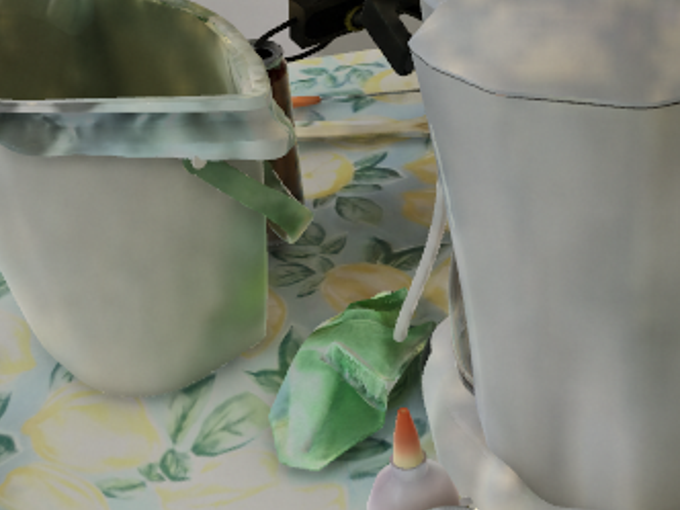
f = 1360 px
- estimated depth of the green cloth at (312,412): 88.4 cm.
- point (291,187) depth value: 107.0 cm.
- point (365,130) to the green cloth at (312,412) straight line: 41.4 cm.
- measured depth of point (554,130): 61.7 cm.
- dist point (566,171) to point (128,443): 40.0 cm.
